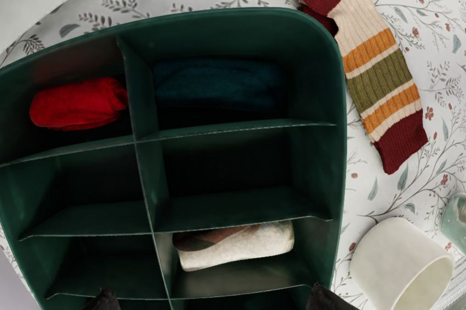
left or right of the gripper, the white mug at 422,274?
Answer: right
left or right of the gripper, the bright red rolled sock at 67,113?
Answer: left
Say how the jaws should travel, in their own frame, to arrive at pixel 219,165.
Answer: right: 0.009m, up: 0.010m and forward: 0.134m
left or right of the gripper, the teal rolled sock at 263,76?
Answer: right
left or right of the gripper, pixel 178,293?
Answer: left
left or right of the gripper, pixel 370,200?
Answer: right
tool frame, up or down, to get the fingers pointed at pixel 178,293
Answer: down
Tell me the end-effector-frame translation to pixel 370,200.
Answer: right: 0.171m, down: 0.026m and forward: 0.129m
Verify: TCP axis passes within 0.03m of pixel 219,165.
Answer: yes
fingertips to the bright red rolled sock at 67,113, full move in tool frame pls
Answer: left: 0.099m, up: 0.067m and forward: 0.095m
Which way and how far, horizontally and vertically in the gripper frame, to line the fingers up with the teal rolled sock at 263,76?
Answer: right: 0.039m and up: 0.086m
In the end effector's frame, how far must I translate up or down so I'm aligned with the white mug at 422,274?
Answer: down: 0.102m
